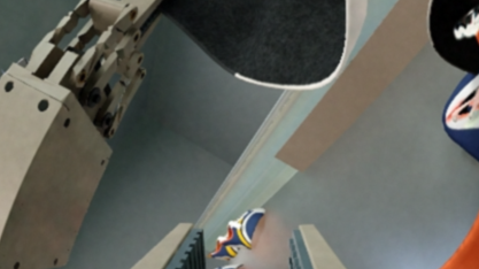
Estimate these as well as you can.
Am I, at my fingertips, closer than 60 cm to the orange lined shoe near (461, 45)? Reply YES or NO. YES
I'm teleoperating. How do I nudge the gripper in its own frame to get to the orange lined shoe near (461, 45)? Shift 20.5 cm right, 11.9 cm up and 15.7 cm forward.
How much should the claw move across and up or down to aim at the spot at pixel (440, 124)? It needs 27.6 cm right and 3.8 cm up.
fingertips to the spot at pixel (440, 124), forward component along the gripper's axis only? About 30.3 cm.
